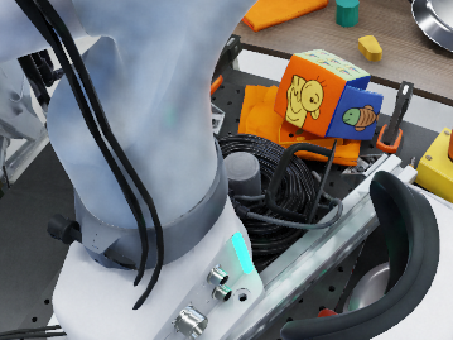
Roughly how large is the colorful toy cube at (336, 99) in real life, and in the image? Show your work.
Actual size: about 12.6 cm
Edge pixels: (281, 77), (378, 116)
Size in pixels = sqrt((378 - 281)^2 + (116 - 77)^2) = 105 px
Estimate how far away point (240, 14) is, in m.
0.254
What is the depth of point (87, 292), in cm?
40.4
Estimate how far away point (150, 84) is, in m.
0.264
